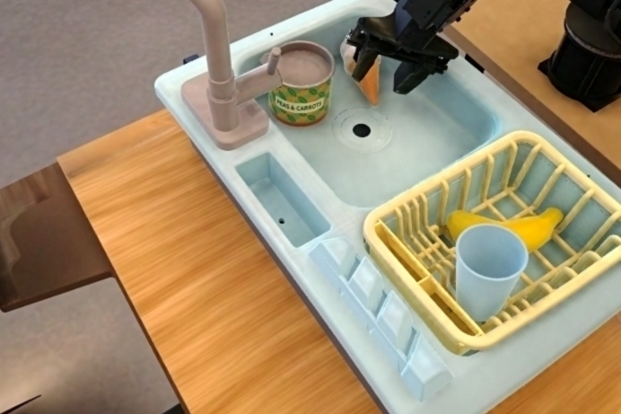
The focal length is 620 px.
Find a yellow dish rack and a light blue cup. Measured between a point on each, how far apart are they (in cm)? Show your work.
Yellow dish rack: pixel (429, 299), depth: about 43.6 cm
Light blue cup: pixel (498, 247), depth: about 44.8 cm
Difference across the image: about 6.4 cm
Depth difference = 44.8 - 43.6 = 1.2 cm
Distance = sqrt(difference across the image^2 + depth difference^2) = sqrt(6.4^2 + 1.2^2) = 6.5 cm
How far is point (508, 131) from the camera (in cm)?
54.2
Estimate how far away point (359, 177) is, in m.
0.582
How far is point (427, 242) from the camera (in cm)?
50.9
